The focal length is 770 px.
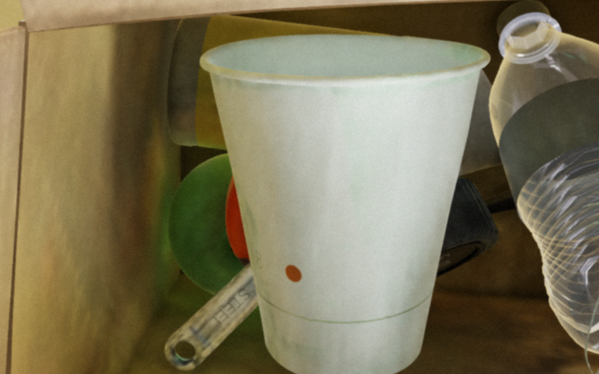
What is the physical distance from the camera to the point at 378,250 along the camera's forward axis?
0.24 metres

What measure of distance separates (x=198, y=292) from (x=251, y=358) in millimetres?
80

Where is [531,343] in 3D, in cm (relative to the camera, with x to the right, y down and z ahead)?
(11.0, 7.4, 36.9)

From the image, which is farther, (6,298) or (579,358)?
(579,358)

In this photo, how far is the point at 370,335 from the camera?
25.5 cm

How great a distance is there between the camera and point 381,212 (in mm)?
236

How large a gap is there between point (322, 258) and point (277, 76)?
0.06 meters

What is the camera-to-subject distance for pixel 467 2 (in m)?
0.39

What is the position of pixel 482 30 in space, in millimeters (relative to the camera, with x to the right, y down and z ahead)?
(94, -81, 396)

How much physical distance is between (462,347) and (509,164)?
9.3 centimetres

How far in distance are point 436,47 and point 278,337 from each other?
11.8 centimetres

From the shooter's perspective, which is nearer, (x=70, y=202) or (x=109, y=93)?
(x=70, y=202)

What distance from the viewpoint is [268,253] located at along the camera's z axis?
253 mm

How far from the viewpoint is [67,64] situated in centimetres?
21.4

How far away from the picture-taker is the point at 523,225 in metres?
0.42

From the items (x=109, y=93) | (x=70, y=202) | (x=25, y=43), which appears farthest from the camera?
(x=109, y=93)

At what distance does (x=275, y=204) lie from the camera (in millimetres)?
242
